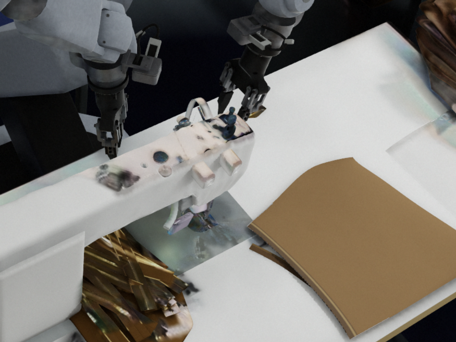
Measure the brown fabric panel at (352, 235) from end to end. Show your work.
Real span ≈ 32.8 cm
Endpoints: (293, 182), (422, 298)
Span in the image = √((422 − 293)² + (298 − 182)²) = 173 px
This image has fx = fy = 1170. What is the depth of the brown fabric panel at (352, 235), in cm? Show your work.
Distance from the camera = focal length × real span ÷ span in the image = 1170 × 32.8 ÷ 173 = 221.8 cm
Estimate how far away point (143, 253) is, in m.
2.037
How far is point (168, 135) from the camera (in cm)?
190.6
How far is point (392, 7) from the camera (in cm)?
284.0
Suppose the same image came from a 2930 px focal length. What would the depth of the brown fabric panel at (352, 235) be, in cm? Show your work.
Distance from the camera = focal length × real span ÷ span in the image = 2930 × 32.8 ÷ 173 = 555.5 cm
